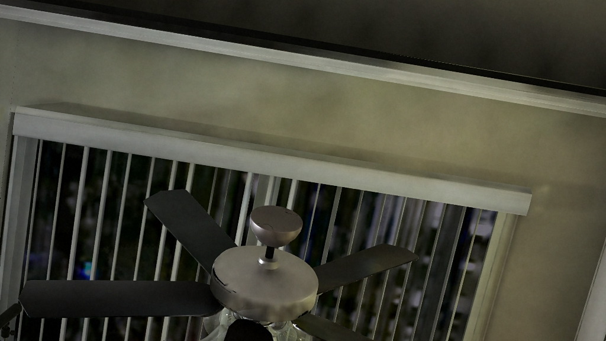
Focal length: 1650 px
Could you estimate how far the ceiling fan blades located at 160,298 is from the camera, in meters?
4.46 metres
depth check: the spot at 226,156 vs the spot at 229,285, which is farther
The spot at 226,156
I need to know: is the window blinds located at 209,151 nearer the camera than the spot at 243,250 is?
Nope
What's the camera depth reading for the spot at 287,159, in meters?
5.60 metres
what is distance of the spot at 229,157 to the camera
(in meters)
5.60 metres
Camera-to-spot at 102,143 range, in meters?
5.57 metres
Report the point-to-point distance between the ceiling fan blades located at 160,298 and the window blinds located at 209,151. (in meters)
1.20 metres
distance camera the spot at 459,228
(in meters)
5.87 metres
